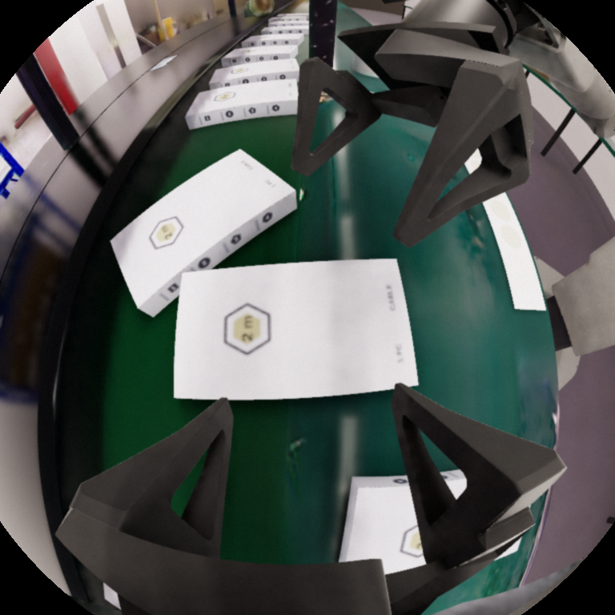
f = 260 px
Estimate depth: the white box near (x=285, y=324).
7.7 inches
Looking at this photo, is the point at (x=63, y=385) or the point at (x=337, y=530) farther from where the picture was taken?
The point at (x=63, y=385)
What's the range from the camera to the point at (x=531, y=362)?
8.2 inches
